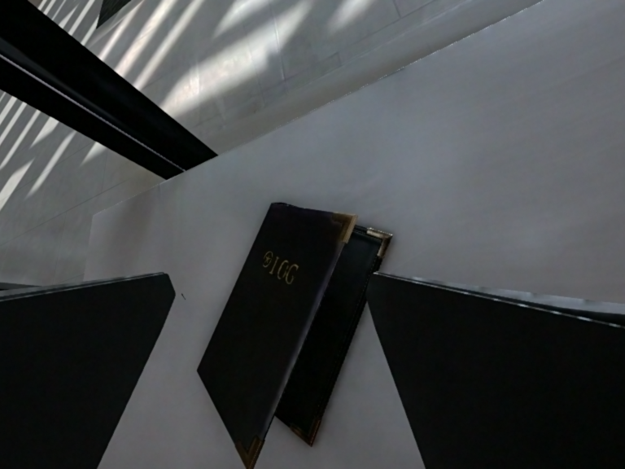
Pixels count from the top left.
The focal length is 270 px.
<question>The surface at x=15, y=63 is how far from the camera? Reply in plain English.</question>
<answer>26.0 cm.</answer>
<question>The black folder at x=273, y=370 is how far from the camera? Reply in plain English.</question>
<answer>22.8 cm.</answer>
<question>The surface at x=221, y=282 is how far from the camera? Reply in plain English.</question>
<answer>35.7 cm.</answer>
<question>The surface at x=577, y=266 is how far from the camera? Reply in plain English.</question>
<answer>24.1 cm.</answer>
<question>The surface at x=171, y=176 is how far from the camera? Reply in plain English.</question>
<answer>47.9 cm.</answer>
<question>The surface at x=614, y=111 is how far from the camera? Reply in plain English.</question>
<answer>26.3 cm.</answer>
<question>Checking: how far is the surface at x=478, y=252 from my camera right now? Reply in plain English.</question>
<answer>Estimated at 26.6 cm.</answer>
<question>Is distance camera to the surface at x=599, y=177 smaller than 60 cm?</question>
<answer>Yes</answer>
